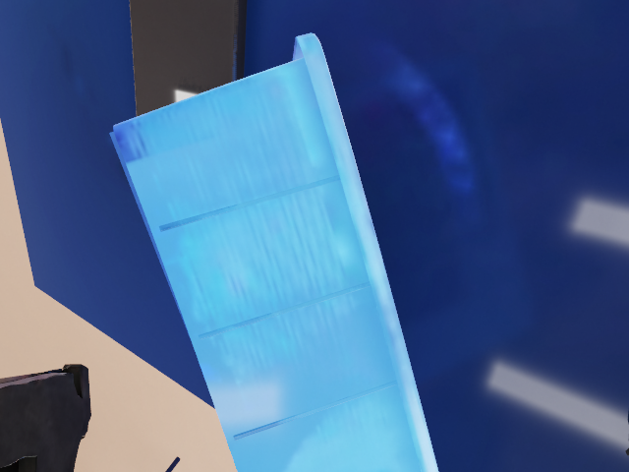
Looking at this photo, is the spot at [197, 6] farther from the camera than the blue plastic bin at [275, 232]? yep
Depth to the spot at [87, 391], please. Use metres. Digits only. 0.067
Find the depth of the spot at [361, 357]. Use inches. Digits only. 4.3
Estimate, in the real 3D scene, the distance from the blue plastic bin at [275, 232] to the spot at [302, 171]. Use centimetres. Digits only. 1.6
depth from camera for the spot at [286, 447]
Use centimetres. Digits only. 11.0
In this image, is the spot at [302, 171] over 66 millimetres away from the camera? yep
